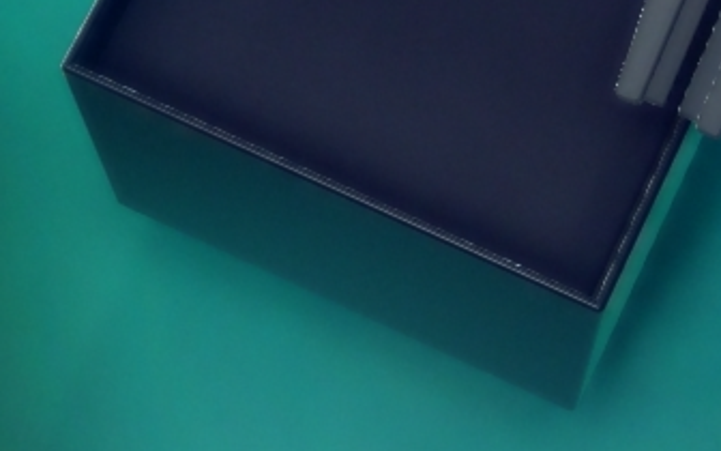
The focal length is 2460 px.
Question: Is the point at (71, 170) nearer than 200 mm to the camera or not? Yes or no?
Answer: No

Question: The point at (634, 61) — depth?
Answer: 349 mm

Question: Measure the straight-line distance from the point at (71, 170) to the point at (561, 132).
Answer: 122 mm

